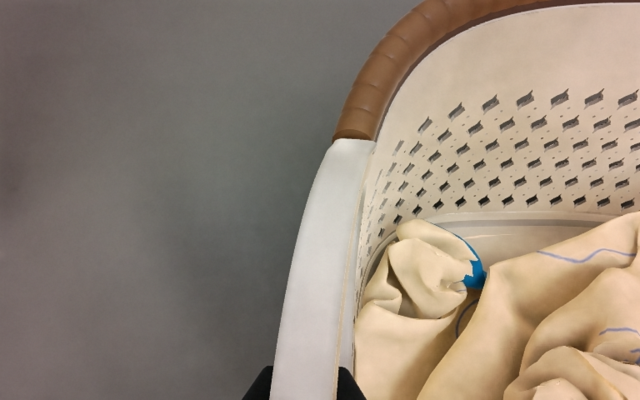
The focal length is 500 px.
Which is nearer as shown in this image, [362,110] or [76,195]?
[362,110]

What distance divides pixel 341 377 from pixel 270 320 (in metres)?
0.17

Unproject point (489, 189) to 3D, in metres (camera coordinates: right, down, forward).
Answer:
(0.082, -0.005, 0.242)

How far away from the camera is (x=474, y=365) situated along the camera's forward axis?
0.606 ft

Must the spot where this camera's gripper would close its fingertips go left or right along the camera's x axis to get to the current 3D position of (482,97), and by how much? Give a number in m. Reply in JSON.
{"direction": "right", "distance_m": 0.058}

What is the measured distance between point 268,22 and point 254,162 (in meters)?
0.10

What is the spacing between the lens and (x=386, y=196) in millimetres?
208

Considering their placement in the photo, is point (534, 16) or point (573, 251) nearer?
point (534, 16)

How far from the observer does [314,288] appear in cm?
8.4

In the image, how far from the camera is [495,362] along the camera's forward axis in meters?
0.18

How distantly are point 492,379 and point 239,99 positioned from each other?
0.688ft

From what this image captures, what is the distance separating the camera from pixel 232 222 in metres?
0.28

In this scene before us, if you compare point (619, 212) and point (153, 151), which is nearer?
point (619, 212)

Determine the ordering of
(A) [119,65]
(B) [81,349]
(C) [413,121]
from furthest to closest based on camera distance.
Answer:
1. (A) [119,65]
2. (B) [81,349]
3. (C) [413,121]

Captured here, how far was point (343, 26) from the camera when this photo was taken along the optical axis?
1.073 ft

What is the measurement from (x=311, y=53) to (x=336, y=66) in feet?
0.06

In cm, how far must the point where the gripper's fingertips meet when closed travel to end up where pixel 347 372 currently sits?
1.2

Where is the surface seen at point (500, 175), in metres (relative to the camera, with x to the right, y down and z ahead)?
(0.083, -0.011, 0.230)

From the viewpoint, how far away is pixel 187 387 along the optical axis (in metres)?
0.25

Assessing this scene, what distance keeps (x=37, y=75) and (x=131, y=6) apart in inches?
2.90

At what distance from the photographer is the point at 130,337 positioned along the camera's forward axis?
255 millimetres

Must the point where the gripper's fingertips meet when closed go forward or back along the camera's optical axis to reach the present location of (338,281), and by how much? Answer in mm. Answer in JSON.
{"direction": "back", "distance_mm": 20}

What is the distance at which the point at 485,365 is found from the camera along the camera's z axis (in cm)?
18.4

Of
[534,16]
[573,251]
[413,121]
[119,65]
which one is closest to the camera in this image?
[534,16]

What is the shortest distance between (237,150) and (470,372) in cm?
17.7

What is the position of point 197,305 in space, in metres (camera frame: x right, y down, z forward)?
(-0.064, 0.055, 0.261)

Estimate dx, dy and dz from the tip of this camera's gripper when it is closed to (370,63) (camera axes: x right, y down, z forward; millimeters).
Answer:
(15, -72, 10)
